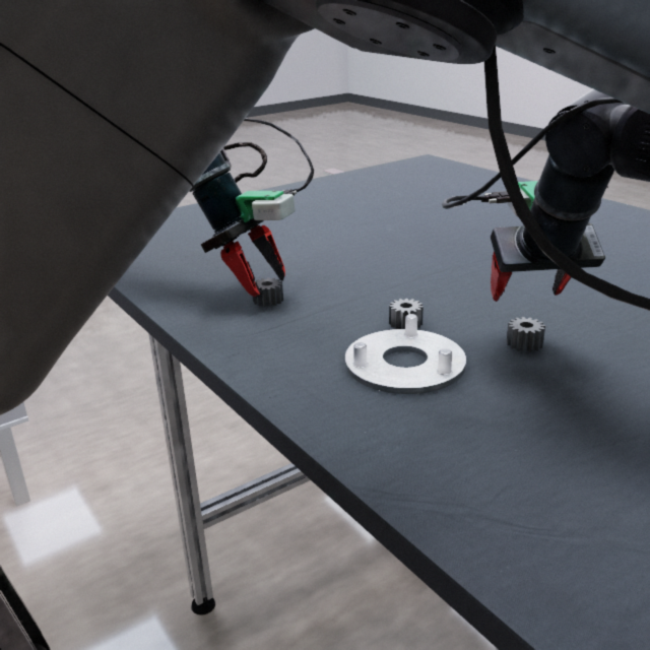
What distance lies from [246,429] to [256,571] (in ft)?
1.991

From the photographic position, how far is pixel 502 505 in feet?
1.971

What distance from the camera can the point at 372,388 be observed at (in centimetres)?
77.3

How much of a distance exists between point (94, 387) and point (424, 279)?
1804 millimetres

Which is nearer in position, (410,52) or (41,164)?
(410,52)

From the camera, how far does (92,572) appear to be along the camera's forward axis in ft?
5.746

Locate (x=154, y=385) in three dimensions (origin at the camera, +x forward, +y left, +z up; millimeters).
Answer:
(2535, 602, -214)

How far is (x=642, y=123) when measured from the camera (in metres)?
0.572

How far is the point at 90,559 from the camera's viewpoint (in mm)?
1791

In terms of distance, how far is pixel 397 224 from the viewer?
1255 millimetres

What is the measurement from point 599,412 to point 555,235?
0.184 meters

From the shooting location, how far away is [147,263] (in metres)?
1.128

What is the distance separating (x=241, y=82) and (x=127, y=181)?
0.078 meters

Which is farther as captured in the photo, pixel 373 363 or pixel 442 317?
pixel 442 317

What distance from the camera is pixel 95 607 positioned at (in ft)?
5.422

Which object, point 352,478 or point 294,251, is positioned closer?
point 352,478

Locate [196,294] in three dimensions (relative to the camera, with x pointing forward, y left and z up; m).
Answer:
(1.015, 0.182, 0.044)
